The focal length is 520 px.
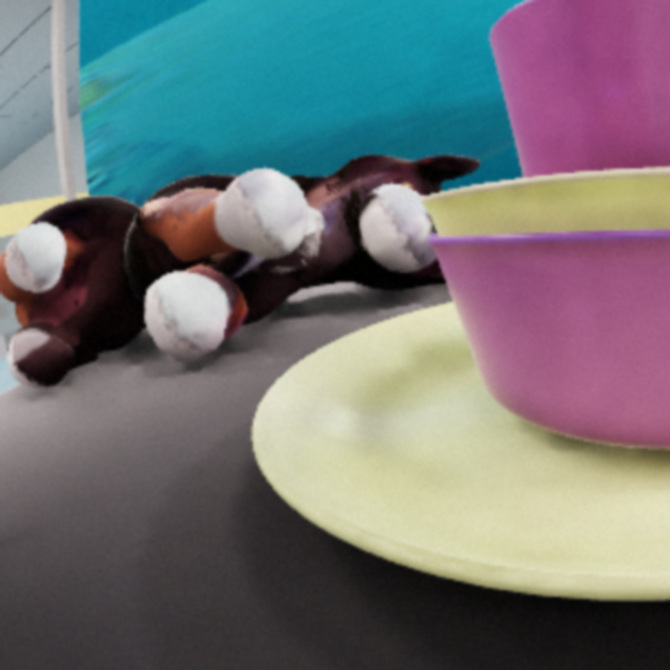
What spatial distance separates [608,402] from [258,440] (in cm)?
6.7

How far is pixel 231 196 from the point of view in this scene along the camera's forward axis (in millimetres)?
265

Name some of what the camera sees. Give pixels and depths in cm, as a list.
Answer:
- yellow bowl [631,198]: 6.9 cm

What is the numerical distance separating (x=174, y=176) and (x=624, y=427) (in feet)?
3.619

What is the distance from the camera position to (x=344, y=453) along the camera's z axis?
115mm

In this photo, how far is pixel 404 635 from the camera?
6.7 cm

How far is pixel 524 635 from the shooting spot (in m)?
0.060

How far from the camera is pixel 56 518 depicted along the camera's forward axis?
13.2 cm

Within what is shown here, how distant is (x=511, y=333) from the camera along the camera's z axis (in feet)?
0.321

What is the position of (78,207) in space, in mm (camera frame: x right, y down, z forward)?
(-204, -101, 373)

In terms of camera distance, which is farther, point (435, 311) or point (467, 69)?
point (467, 69)

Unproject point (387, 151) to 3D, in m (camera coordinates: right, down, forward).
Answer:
(0.077, -0.313, 0.857)

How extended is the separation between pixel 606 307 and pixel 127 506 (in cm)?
12.5

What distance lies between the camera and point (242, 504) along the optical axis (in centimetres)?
11.8

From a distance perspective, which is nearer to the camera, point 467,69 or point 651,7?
point 651,7

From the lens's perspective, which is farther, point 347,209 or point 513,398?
point 347,209

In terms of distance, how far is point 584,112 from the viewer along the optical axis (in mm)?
88
